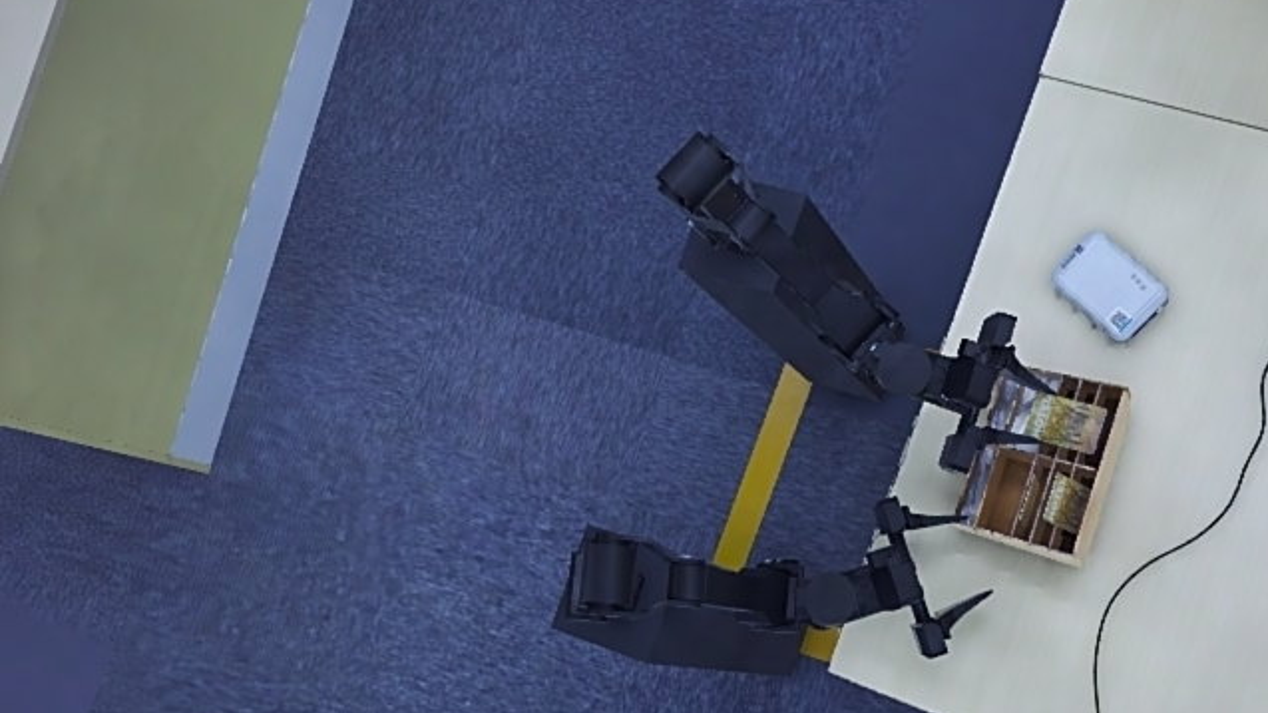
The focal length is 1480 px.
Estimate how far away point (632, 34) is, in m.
2.930
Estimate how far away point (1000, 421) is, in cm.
176.8
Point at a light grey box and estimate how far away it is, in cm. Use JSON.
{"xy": [1089, 287], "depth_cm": 179.3}
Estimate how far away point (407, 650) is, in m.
2.746
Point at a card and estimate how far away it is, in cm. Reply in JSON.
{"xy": [1048, 425], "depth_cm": 167.0}
